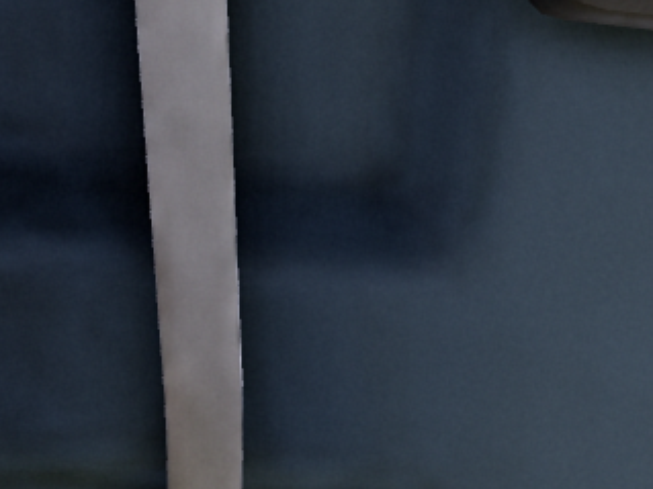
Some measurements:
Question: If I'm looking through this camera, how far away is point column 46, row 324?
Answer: ~10.6 centimeters

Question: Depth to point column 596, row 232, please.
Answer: ~10.9 centimeters

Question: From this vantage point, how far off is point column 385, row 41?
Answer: ~11.1 centimeters

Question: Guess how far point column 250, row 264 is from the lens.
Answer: ~10.7 centimeters

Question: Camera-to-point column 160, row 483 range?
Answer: ~11.9 centimeters

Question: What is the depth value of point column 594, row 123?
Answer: ~10.6 centimeters

